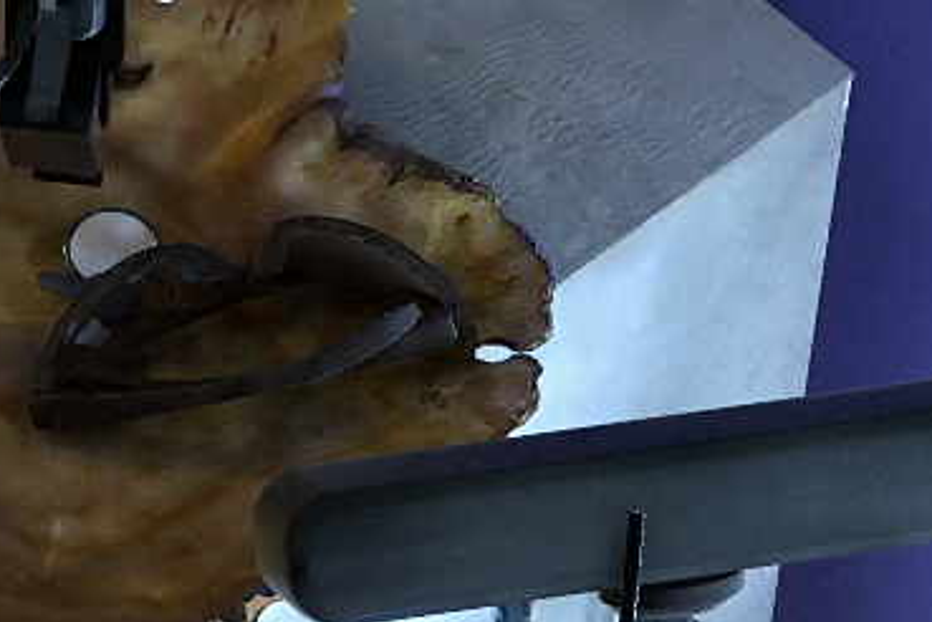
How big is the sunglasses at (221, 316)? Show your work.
Real span ≈ 12.6 cm
Endpoints: (38, 357), (441, 268)
Span in the image = √((441 − 38)² + (357 − 268)²) = 413 px
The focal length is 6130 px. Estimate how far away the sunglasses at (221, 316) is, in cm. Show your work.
Depth = focal length × real span / span in the image = 6130 × 12.6 / 413 = 187.0 cm
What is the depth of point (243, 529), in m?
1.834
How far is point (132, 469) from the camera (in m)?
1.857
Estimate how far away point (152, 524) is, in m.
1.841
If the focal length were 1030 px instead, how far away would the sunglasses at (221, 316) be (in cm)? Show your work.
Depth = focal length × real span / span in the image = 1030 × 12.6 / 413 = 31.4 cm
